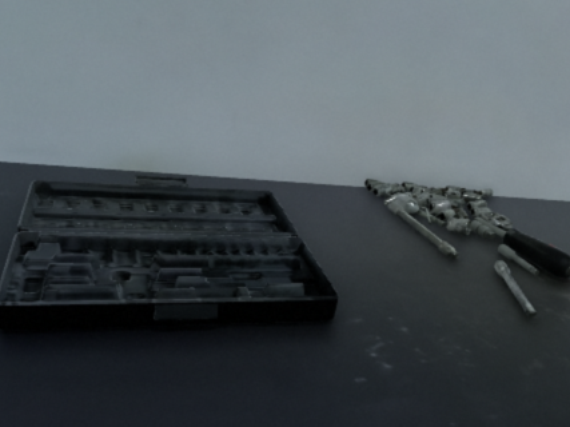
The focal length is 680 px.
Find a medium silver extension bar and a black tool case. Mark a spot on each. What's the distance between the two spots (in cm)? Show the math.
Medium silver extension bar: at (510, 282), depth: about 61.9 cm
Black tool case: at (216, 240), depth: about 56.4 cm
Difference across the image: about 25.9 cm
Depth difference = 61.9 - 56.4 = 5.5 cm
Straight-line distance = sqrt(difference across the image^2 + depth difference^2) = sqrt(25.9^2 + 5.5^2) = 26.5 cm
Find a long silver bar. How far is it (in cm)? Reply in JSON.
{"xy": [397, 210], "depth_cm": 76.3}
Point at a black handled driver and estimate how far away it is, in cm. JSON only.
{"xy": [547, 259], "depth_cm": 66.7}
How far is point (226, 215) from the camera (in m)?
0.644
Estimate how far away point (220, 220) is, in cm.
63.6
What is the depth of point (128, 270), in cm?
50.7
